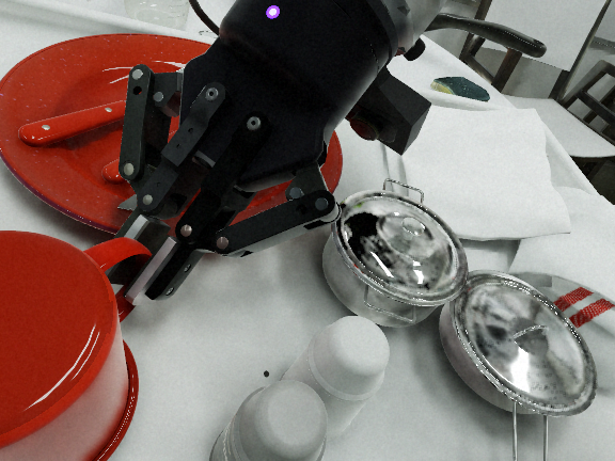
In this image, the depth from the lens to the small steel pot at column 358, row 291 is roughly 27.4cm.
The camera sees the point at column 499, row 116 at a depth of 46.2cm.
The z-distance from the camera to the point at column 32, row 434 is 13.2cm.
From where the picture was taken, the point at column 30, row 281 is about 15.3cm away.
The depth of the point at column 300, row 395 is 16.8cm.
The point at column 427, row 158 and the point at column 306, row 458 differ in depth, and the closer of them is the point at column 306, row 458.
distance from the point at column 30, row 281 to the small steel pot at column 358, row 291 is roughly 17.8cm
